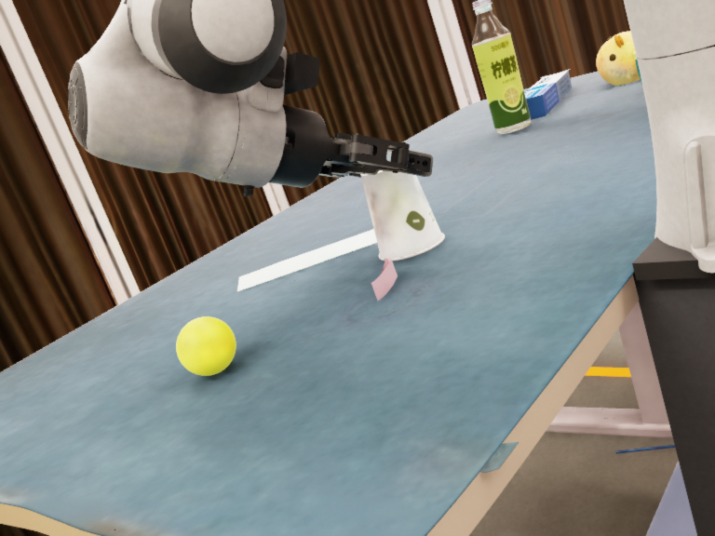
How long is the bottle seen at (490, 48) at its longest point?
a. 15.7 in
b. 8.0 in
b. 8.0 in
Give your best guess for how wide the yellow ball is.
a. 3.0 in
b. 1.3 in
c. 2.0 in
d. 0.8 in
c. 2.0 in
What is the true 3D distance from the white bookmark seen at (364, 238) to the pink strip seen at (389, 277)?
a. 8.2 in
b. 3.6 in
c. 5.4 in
a. 8.2 in
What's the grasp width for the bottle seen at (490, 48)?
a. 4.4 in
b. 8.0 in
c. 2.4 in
c. 2.4 in
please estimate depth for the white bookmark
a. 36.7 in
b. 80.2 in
a. 36.7 in
